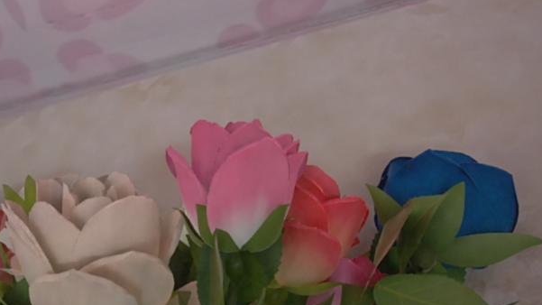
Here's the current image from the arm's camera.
Operator: Determine the distance from the dark blue rose at pixel (417, 230) to the spot at (392, 207). Measure in centimetres. Just the number.
Robot: 2.8
Operator: How distant is the spot at (450, 26) from the spot at (473, 31)? Measure in centimetres. Just the number.
Robot: 1.5
Operator: Any idea how far the spot at (463, 292) is from the spot at (491, 253)? Measure in centimetres. Just the number.
Robot: 3.2
Operator: So how far is the spot at (45, 79) from the spot at (521, 213)? Measure in centimetres. Just the number.
Robot: 33.3
